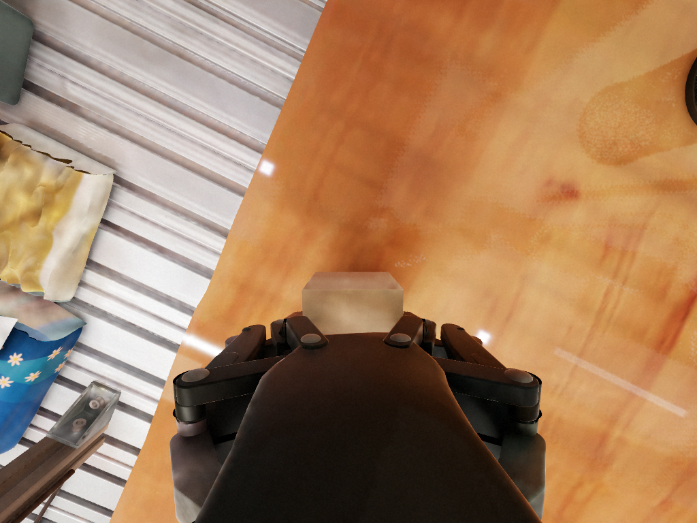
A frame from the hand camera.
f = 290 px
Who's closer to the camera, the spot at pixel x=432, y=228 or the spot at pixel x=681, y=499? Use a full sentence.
The nearer to the camera, of the spot at pixel x=432, y=228 and the spot at pixel x=681, y=499, is the spot at pixel x=432, y=228.
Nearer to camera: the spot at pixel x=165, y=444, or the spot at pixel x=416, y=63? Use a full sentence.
Of the spot at pixel x=165, y=444 and the spot at pixel x=416, y=63, the one in front from the camera's view is the spot at pixel x=416, y=63.
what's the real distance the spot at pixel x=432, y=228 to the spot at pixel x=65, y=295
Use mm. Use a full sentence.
The distance of the spot at pixel x=432, y=228 from the spot at pixel x=65, y=295 is about 329mm.
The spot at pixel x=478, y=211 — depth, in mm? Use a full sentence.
The z-distance from the camera to the spot at pixel x=478, y=211 is 248mm.
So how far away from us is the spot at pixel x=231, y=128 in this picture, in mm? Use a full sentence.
The distance between the camera and the spot at pixel x=231, y=128 comes out to 252mm.
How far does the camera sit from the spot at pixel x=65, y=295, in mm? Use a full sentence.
The estimated depth of the spot at pixel x=65, y=295 from the camera is 253mm.
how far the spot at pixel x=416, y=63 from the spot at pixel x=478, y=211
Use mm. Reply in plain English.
Straight-line distance, the spot at pixel x=416, y=63 to the spot at pixel x=478, y=211: 131mm.
